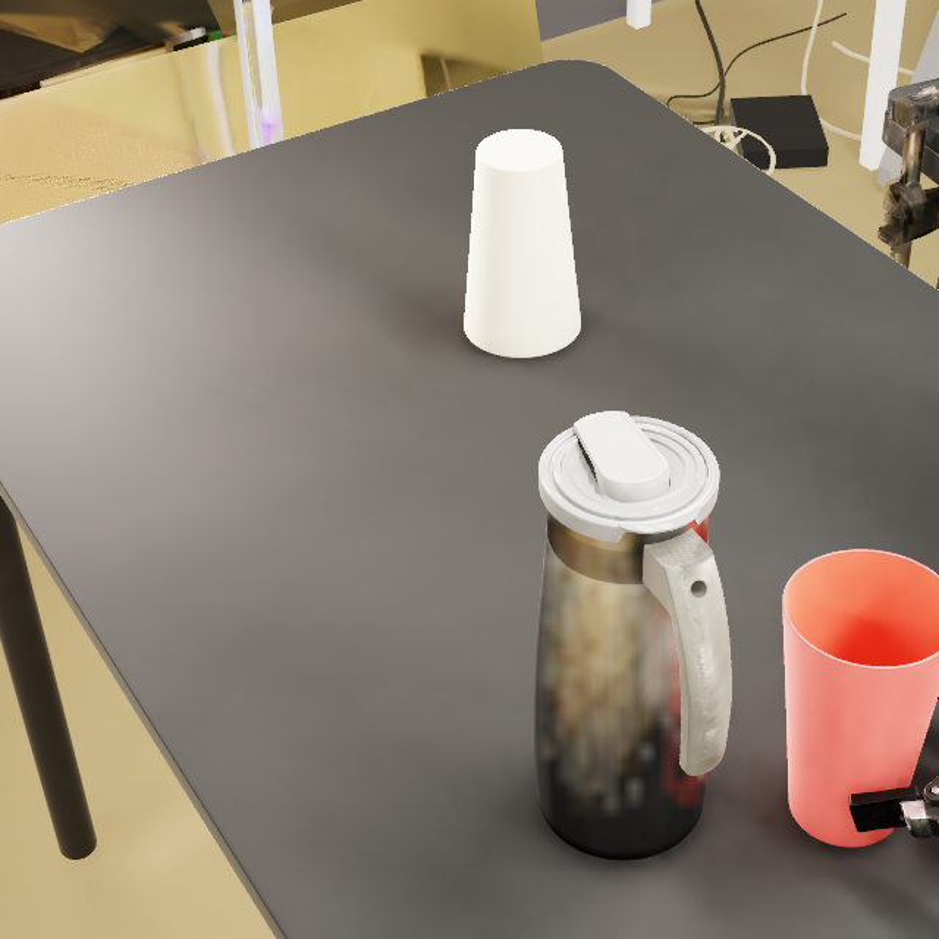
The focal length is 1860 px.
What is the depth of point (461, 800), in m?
1.034
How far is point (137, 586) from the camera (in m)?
1.183
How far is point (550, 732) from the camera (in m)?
0.961
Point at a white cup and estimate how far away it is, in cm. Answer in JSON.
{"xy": [520, 182], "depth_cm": 128.9}
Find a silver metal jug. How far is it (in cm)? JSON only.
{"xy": [644, 647], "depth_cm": 90.2}
